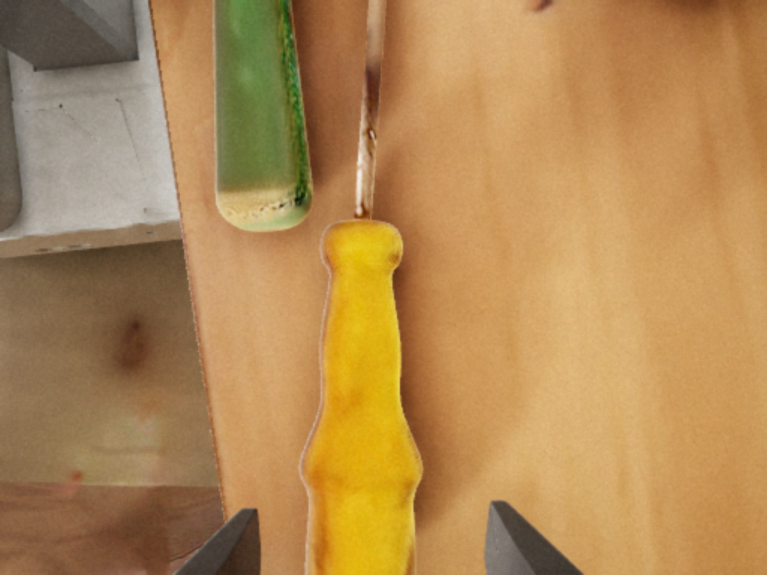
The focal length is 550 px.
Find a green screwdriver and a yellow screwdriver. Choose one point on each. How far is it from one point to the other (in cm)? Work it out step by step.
Green screwdriver: at (247, 150), depth: about 11.5 cm
Yellow screwdriver: at (361, 506), depth: about 11.2 cm
Gap across the image: about 7.7 cm
Depth gap = 11.5 - 11.2 = 0.3 cm
Distance = sqrt(gap across the image^2 + depth gap^2) = sqrt(7.7^2 + 0.3^2) = 7.7 cm
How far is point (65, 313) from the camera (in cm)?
88.9
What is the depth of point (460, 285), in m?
0.14
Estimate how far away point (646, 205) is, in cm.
13.7
